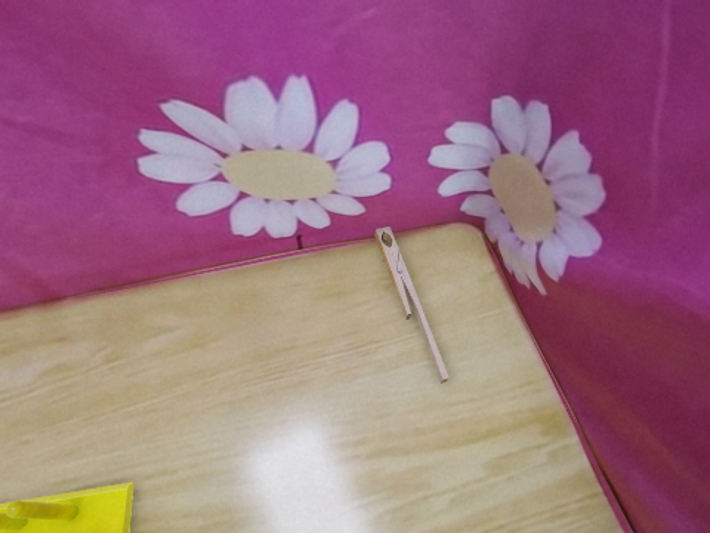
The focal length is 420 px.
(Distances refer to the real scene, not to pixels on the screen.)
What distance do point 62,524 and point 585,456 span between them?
399mm

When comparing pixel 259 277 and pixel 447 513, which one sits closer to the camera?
pixel 447 513

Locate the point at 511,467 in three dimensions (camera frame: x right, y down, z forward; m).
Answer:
(0.129, 0.165, 0.341)

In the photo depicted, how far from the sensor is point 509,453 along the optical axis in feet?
1.134

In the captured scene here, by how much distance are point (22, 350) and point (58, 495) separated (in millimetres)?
130

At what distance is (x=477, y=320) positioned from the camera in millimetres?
405

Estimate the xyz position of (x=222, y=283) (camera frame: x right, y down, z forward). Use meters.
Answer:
(-0.126, 0.017, 0.418)

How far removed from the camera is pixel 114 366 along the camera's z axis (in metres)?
0.377

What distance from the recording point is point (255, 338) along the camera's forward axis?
392mm

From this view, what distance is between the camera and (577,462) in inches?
13.50

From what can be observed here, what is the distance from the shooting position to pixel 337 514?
1.061ft

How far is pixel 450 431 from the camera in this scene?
354 mm

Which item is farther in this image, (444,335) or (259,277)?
(259,277)

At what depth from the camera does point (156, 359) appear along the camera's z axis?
381mm

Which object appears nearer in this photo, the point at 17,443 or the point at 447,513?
the point at 447,513

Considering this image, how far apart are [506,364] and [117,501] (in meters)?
0.327

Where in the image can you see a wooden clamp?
(394,253)

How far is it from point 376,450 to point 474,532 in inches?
3.71
